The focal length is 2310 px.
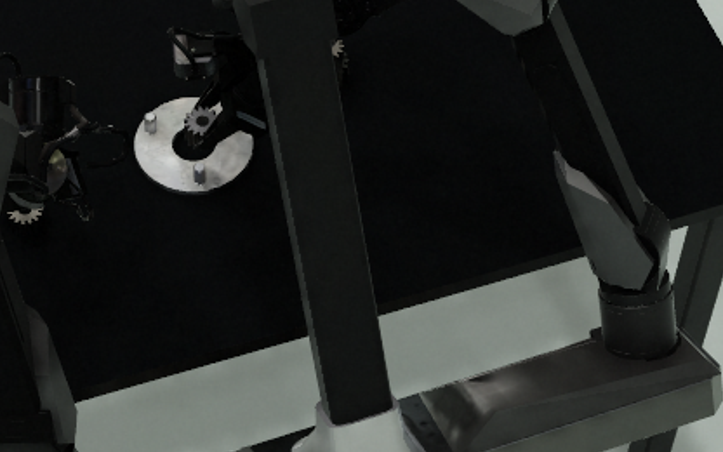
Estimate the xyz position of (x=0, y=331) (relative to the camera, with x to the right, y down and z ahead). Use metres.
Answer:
(-0.346, 0.101, 2.209)

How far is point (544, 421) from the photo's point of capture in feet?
8.06

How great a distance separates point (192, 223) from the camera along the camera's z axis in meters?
2.61

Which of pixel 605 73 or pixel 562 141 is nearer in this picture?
pixel 562 141

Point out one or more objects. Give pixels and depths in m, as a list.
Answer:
- round plate [218, 166]: 2.646 m

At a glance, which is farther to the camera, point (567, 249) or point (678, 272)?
point (678, 272)

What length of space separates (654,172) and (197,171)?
52.6 centimetres

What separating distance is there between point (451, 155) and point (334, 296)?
414 mm

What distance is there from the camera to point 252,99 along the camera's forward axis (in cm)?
250.3

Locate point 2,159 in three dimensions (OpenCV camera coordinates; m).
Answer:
(-0.335, -0.063, 2.154)

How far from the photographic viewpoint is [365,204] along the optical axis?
263.3cm

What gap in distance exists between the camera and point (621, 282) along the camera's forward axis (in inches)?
96.94

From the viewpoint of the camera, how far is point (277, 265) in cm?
257.9

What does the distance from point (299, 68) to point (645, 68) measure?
2.257ft

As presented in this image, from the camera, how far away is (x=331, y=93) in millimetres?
2224

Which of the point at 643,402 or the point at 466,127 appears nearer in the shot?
the point at 643,402

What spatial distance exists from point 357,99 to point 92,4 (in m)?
0.35

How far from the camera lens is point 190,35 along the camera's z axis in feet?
8.07
